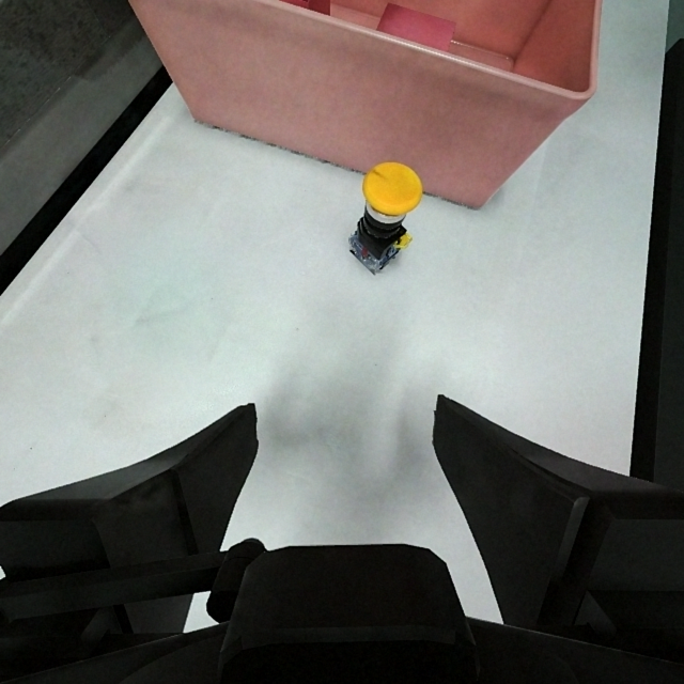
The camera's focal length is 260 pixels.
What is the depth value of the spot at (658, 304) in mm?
249
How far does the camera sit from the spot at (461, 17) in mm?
285
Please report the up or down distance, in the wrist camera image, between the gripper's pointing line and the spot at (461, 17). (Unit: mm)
up: 322
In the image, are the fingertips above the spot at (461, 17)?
no
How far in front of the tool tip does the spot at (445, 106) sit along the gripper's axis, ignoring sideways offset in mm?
110
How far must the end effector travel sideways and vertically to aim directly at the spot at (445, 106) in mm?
right: 70; up: 169
